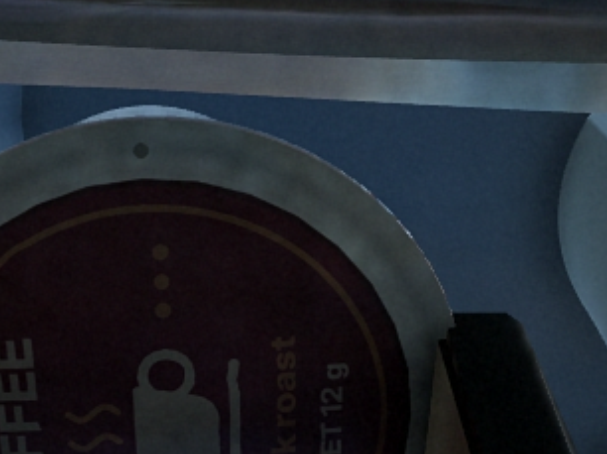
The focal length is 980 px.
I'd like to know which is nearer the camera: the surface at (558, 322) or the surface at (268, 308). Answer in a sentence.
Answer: It's the surface at (268, 308).
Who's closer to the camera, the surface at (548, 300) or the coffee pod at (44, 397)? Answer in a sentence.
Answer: The coffee pod at (44, 397) is the nearer one.
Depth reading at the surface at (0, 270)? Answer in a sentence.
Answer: That's 72 millimetres.
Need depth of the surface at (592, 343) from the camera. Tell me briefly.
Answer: Depth: 210 millimetres.
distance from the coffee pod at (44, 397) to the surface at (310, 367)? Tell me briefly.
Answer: Roughly 21 millimetres.
